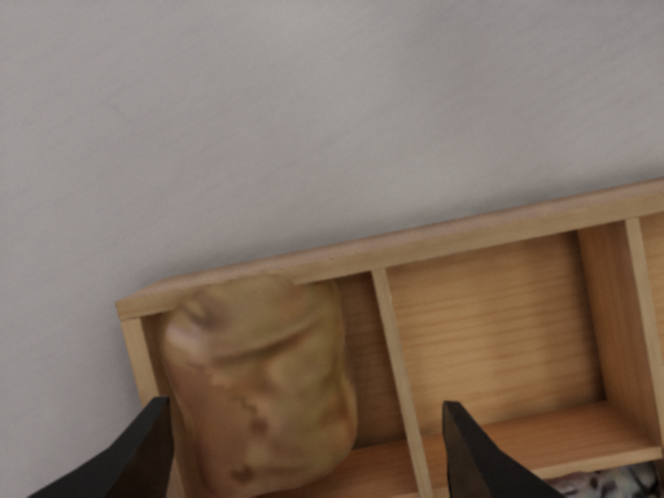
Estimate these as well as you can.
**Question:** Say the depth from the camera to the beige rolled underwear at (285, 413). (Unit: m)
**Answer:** About 0.207 m.

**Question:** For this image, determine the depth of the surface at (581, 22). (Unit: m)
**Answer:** About 0.240 m.

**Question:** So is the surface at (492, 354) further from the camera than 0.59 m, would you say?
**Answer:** No.

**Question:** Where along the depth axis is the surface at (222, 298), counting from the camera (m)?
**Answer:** About 0.194 m.

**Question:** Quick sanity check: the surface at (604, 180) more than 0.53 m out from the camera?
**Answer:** No.

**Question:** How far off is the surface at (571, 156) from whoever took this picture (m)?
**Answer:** About 0.245 m.

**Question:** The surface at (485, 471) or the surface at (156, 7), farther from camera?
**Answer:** The surface at (156, 7).

